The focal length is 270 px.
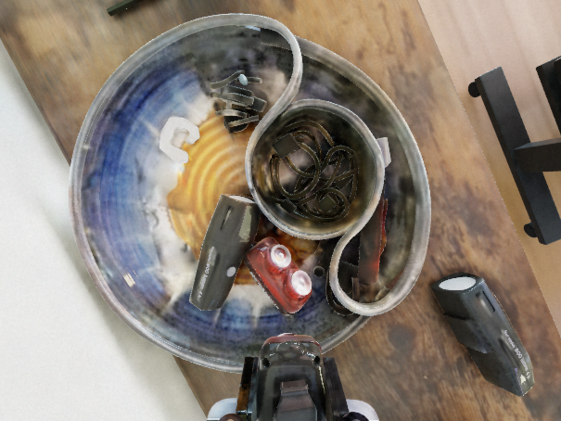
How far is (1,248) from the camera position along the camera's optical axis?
182 mm

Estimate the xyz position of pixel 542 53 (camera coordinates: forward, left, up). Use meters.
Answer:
(0.888, -0.864, 0.516)

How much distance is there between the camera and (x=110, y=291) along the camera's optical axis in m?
0.23

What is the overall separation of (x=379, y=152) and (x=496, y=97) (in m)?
0.91

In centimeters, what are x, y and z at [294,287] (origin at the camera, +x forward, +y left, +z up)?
(21.1, -1.1, -6.0)

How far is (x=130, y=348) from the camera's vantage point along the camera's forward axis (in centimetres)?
23.9

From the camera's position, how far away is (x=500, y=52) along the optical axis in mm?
897

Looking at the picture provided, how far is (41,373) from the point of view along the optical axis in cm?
17.1

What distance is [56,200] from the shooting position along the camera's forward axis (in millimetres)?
236

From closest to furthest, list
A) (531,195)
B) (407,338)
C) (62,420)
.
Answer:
(62,420) → (407,338) → (531,195)

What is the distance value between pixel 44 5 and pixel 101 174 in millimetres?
172

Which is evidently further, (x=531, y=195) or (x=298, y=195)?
(x=531, y=195)

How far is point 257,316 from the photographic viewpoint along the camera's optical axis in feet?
0.82

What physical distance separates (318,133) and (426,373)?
0.25 m

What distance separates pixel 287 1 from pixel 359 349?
1.073 feet

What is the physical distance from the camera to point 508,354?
21.8 centimetres

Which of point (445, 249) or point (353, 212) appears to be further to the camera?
point (445, 249)
